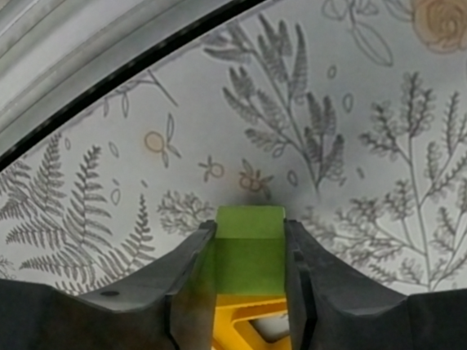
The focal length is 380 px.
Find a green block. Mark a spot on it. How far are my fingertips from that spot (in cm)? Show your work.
Where the fingertips would meet: at (249, 217), depth ≈ 13.7 cm
Green block: at (253, 271), depth ≈ 13.2 cm
Ahead = object depth - fingertip depth = 13.2 - 13.7 = -0.5 cm
Right of the fingertips ≈ 0.2 cm
Down from the fingertips ≈ 1.8 cm
Straight-line distance = √(ahead² + right² + down²) = √((-0.5)² + 0.2² + 1.8²) = 1.9 cm
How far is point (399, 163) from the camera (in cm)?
14.8
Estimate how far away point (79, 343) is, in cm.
3.5
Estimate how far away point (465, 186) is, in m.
0.15
